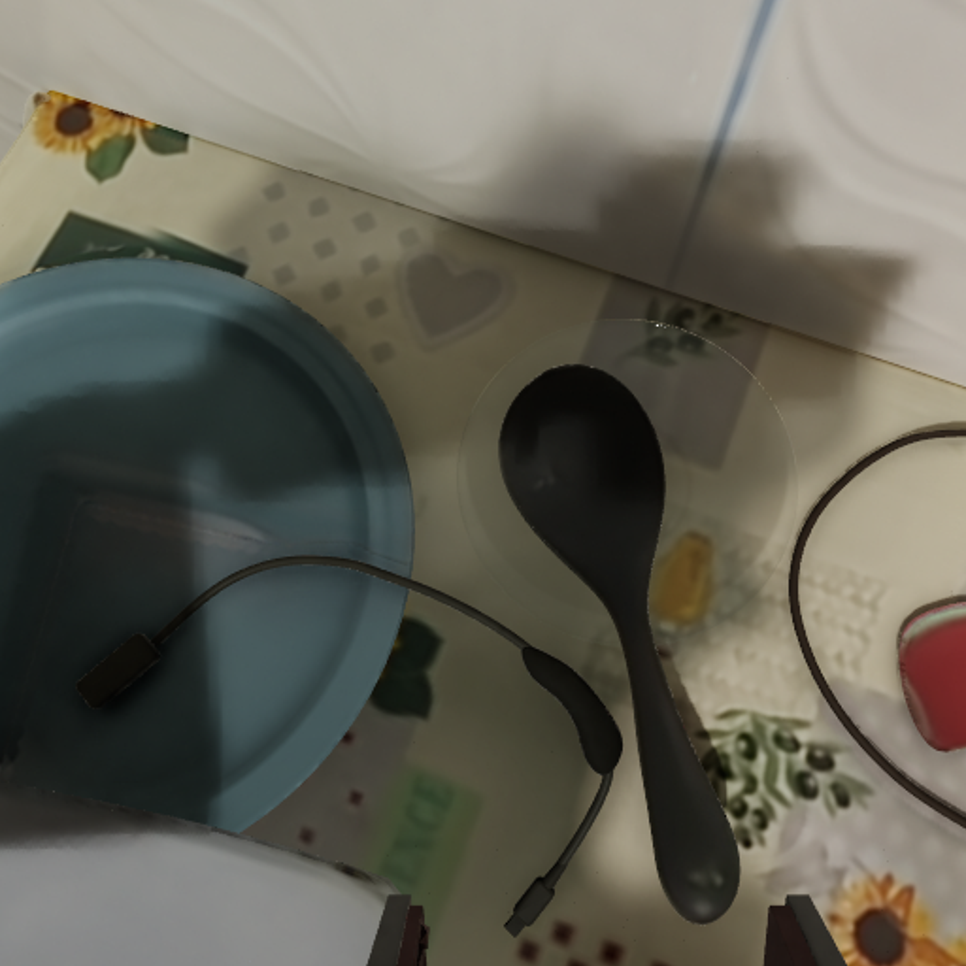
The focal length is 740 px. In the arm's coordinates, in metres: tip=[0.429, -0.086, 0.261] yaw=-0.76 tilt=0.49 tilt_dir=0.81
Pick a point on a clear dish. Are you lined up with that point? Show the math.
Clear dish: at (683, 383)
Where the gripper would land: (554, 792)
Error right in the picture: about 0.058 m
Error up in the picture: about 0.171 m
Picture right, in the arm's axes = (cos(yaw), sin(yaw)) = (cos(-0.76), sin(-0.76)) = (0.725, -0.689)
Picture up, in the arm's axes = (-sin(yaw), cos(yaw)) = (0.689, 0.725)
Move = error right * picture right + error up * picture up = 0.058 * (0.725, -0.689) + 0.171 * (0.689, 0.725) = (0.160, 0.084) m
Goal = tip + move = (0.429, -0.086) + (0.160, 0.084) = (0.589, -0.002) m
Distance to move = sqrt(0.160^2 + 0.084^2) = 0.181 m
Lined up (within 0.02 m)? 0.181 >= 0.02, so no
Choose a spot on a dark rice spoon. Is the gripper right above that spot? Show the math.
Dark rice spoon: at (563, 433)
Where the gripper would land: (554, 792)
Error right in the picture: about 0.004 m
Error up in the picture: about 0.147 m
Picture right, in the arm's axes = (cos(yaw), sin(yaw)) = (cos(-0.76), sin(-0.76)) = (0.725, -0.689)
Picture up, in the arm's axes = (-sin(yaw), cos(yaw)) = (0.689, 0.725)
Move = error right * picture right + error up * picture up = 0.004 * (0.725, -0.689) + 0.147 * (0.689, 0.725) = (0.104, 0.104) m
Goal = tip + move = (0.429, -0.086) + (0.104, 0.104) = (0.533, 0.018) m
Distance to move = sqrt(0.104^2 + 0.104^2) = 0.147 m
Lined up (within 0.02 m)? 0.147 >= 0.02, so no
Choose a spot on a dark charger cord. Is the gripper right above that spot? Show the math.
Dark charger cord: at (793, 599)
Where the gripper would land: (554, 792)
Error right in the picture: about 0.100 m
Error up in the picture: about 0.077 m
Picture right, in the arm's axes = (cos(yaw), sin(yaw)) = (cos(-0.76), sin(-0.76)) = (0.725, -0.689)
Picture up, in the arm's axes = (-sin(yaw), cos(yaw)) = (0.689, 0.725)
Move = error right * picture right + error up * picture up = 0.100 * (0.725, -0.689) + 0.077 * (0.689, 0.725) = (0.126, -0.013) m
Goal = tip + move = (0.429, -0.086) + (0.126, -0.013) = (0.555, -0.099) m
Distance to move = sqrt(0.126^2 + (-0.013)^2) = 0.127 m
Lined up (within 0.02 m)? 0.127 >= 0.02, so no
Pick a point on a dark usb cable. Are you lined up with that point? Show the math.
Dark usb cable: at (106, 680)
Where the gripper would land: (554, 792)
Error right in the picture: about -0.179 m
Error up in the picture: about 0.043 m
Picture right, in the arm's axes = (cos(yaw), sin(yaw)) = (cos(-0.76), sin(-0.76)) = (0.725, -0.689)
Picture up, in the arm's axes = (-sin(yaw), cos(yaw)) = (0.689, 0.725)
Move = error right * picture right + error up * picture up = -0.179 * (0.725, -0.689) + 0.043 * (0.689, 0.725) = (-0.100, 0.155) m
Goal = tip + move = (0.429, -0.086) + (-0.100, 0.155) = (0.329, 0.069) m
Distance to move = sqrt((-0.100)^2 + 0.155^2) = 0.184 m
Lined up (within 0.02 m)? 0.184 >= 0.02, so no
